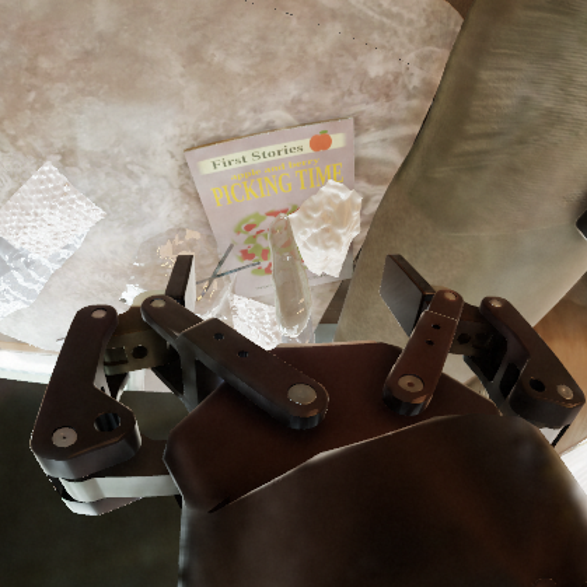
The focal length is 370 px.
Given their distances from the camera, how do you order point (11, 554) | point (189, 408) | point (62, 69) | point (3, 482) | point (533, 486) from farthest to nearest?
1. point (3, 482)
2. point (11, 554)
3. point (62, 69)
4. point (189, 408)
5. point (533, 486)

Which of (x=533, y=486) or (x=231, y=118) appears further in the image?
(x=231, y=118)

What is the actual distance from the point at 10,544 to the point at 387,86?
0.606 metres

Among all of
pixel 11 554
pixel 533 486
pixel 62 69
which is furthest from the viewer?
pixel 11 554

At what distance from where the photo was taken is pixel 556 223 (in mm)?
243

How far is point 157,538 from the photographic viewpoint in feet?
1.054

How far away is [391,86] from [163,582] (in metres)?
0.534

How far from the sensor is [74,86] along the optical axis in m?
0.220

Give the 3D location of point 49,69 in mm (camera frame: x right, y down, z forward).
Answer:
(-187, -175, 201)

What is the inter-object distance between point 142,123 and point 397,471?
31.0cm

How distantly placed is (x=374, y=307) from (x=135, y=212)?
0.270 metres

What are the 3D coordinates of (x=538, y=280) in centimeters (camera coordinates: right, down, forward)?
(22.9, -0.6, 29.0)

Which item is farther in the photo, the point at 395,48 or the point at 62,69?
the point at 395,48

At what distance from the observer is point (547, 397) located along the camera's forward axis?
3.17 inches

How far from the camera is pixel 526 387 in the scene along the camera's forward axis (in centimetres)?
8.4

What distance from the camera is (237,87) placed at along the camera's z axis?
256mm

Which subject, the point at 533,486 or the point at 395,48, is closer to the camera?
the point at 533,486

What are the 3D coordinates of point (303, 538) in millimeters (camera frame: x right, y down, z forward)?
(2, 27, 34)

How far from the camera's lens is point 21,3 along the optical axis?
15.0 cm

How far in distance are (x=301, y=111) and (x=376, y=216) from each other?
137mm

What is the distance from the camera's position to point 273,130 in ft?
0.956

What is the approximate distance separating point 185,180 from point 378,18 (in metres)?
0.225

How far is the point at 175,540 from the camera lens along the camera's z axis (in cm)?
32.6
